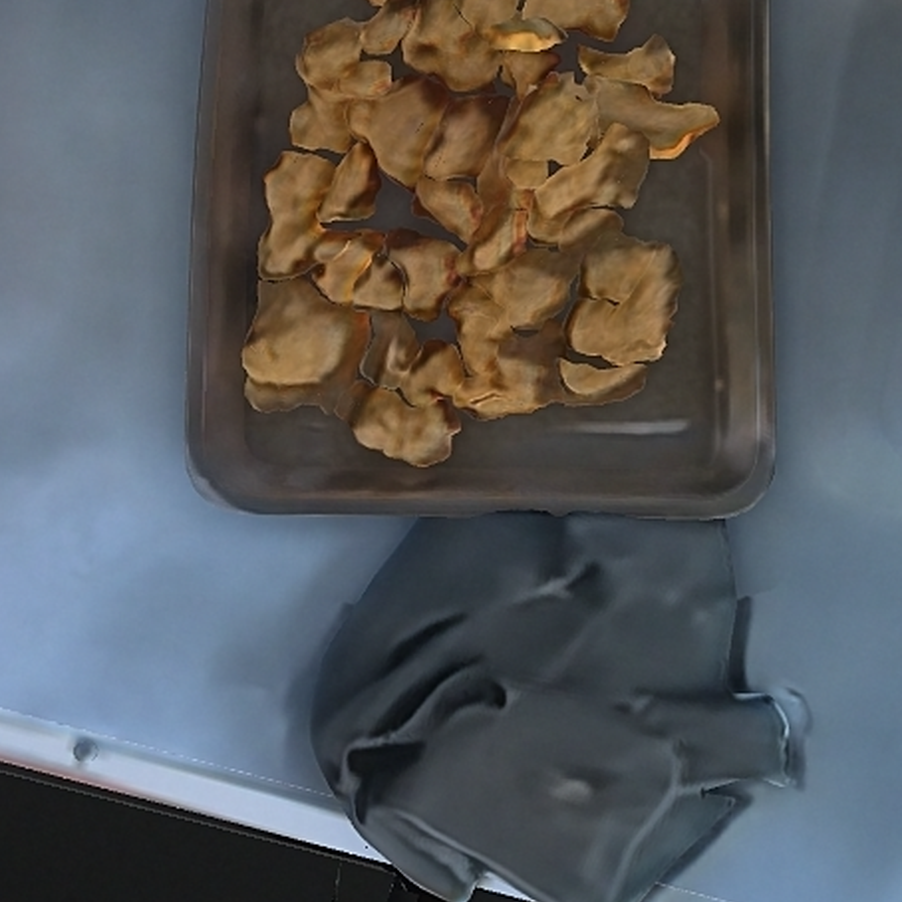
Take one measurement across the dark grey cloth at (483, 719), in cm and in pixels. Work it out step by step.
Physical size ≈ 20.1 cm
Endpoints: (309, 714), (788, 728)
Size in pixels = √((788 − 309)² + (728 − 714)²) = 479 px
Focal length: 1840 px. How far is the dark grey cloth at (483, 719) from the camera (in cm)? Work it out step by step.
Depth = focal length × physical size / size in pixels = 1840 × 20.1 / 479 = 77.2 cm
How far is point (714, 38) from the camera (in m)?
0.831
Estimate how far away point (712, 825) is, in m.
0.787
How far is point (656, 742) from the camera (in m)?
0.776
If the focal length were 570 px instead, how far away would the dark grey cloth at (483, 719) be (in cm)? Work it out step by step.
Depth = focal length × physical size / size in pixels = 570 × 20.1 / 479 = 23.9 cm
